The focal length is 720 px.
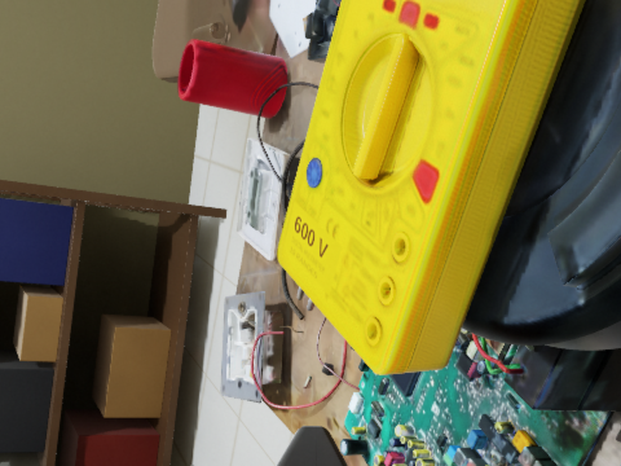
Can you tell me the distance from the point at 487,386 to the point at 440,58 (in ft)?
0.70

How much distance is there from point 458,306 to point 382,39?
77 millimetres

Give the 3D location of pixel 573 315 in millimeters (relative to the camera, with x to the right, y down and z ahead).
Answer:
(61, 19, 169)

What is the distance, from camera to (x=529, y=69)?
0.17 m

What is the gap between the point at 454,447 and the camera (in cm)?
35.9

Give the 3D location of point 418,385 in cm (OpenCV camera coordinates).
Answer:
(6.0, 8.4, 39.8)

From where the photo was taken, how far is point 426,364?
0.660 feet

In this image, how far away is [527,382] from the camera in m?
0.27

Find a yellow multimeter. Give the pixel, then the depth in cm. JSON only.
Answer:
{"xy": [381, 214], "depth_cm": 19.8}

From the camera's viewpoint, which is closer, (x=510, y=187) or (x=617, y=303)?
(x=617, y=303)

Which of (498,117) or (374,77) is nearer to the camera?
(498,117)

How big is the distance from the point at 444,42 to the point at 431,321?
7.3cm

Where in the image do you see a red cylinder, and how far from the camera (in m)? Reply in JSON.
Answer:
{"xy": [198, 83], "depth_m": 0.593}

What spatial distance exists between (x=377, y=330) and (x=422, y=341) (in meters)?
0.01

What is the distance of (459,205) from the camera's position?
180 millimetres

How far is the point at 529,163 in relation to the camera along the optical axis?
186 mm

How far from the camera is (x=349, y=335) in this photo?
20.8 cm

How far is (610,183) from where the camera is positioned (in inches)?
6.15
